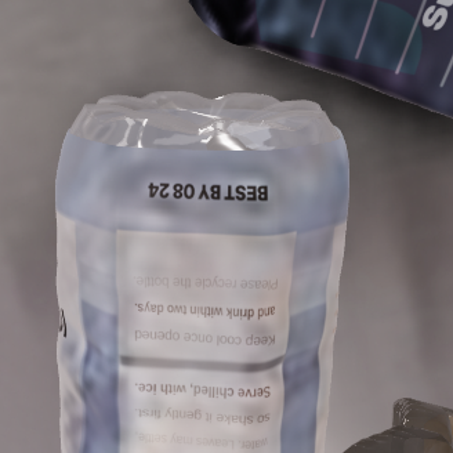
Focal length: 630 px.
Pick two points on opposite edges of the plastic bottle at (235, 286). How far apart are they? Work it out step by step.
True size: about 5.9 cm
Endpoints: (56, 286), (338, 286)
Size in the image = 338 - 56 = 282 px
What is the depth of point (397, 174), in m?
0.168
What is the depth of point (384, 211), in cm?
17.1
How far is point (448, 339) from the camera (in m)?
0.177
